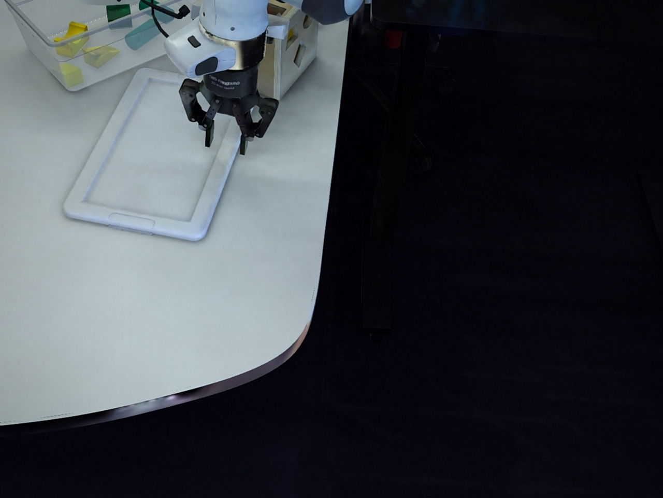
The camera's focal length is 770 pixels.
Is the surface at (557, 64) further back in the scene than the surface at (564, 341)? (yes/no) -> yes
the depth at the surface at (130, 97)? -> About 1.23 m from the camera.
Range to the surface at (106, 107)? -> Roughly 1.23 m from the viewpoint.
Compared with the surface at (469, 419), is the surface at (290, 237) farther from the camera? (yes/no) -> no
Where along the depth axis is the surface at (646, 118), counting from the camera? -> 2.49 m from the camera.
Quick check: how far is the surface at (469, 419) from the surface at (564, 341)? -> roughly 0.35 m
